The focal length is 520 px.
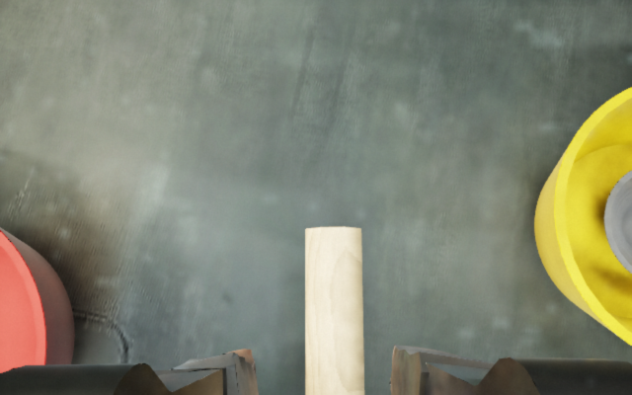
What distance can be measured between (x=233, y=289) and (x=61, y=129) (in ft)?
0.340

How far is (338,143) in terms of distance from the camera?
8.82 inches

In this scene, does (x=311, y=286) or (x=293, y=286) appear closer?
(x=311, y=286)

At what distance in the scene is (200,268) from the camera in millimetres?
218

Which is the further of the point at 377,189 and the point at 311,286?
the point at 377,189

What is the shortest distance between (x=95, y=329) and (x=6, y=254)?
48 mm

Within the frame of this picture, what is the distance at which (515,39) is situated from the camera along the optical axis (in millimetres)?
229

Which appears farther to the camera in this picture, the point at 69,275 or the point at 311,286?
the point at 69,275

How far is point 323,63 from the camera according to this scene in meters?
0.230

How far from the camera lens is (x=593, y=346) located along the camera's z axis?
8.20 inches

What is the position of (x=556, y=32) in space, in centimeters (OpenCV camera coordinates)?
(10.5, -7.2, 22.9)

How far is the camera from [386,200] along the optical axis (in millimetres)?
220

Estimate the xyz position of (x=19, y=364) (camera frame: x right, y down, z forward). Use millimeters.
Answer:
(-119, 67, 209)

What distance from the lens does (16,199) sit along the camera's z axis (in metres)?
0.224

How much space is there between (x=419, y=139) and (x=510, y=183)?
0.138 ft

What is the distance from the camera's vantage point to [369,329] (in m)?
0.212

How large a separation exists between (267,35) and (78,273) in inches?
5.14
